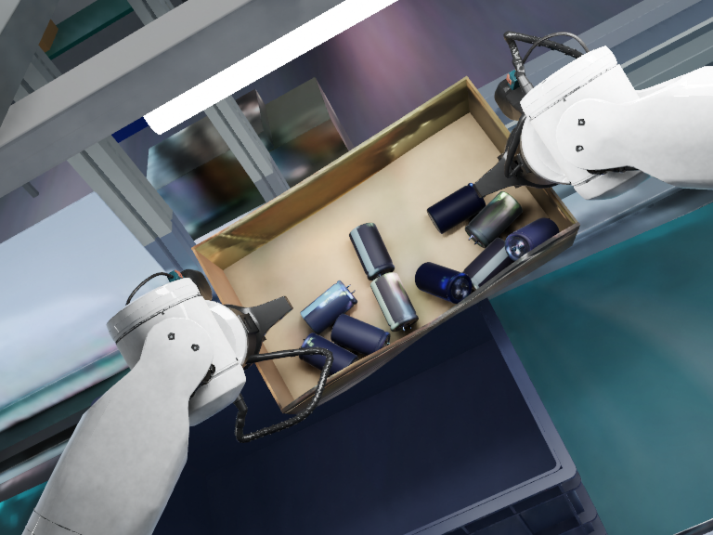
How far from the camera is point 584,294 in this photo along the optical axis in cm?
120.0

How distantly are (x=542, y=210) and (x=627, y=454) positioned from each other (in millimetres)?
407

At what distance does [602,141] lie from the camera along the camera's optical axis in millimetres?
516

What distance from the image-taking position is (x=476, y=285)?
2.669 ft

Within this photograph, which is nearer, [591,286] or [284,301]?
[284,301]

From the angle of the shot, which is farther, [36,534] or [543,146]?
[543,146]

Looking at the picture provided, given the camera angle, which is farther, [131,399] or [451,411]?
[451,411]

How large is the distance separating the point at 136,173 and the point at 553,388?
772mm

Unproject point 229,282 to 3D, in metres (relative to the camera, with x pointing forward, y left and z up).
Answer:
(0.906, 0.160, -0.019)

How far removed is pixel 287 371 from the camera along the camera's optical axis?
2.834 feet

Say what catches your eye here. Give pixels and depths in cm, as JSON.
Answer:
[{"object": "striped capacitor", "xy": [331, 303], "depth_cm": 83.8}, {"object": "shiny grey-green capacitor", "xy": [483, 233], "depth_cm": 82.6}, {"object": "navy blue capacitor", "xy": [465, 207], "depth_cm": 83.9}]

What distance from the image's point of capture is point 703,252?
3.803ft

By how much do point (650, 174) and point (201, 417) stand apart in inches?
14.69

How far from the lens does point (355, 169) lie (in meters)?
0.866

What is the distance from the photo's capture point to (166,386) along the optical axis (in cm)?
51.0

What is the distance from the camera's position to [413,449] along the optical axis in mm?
1156

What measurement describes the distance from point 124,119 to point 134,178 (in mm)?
796

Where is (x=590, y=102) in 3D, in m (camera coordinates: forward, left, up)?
(0.517, -0.167, 0.117)
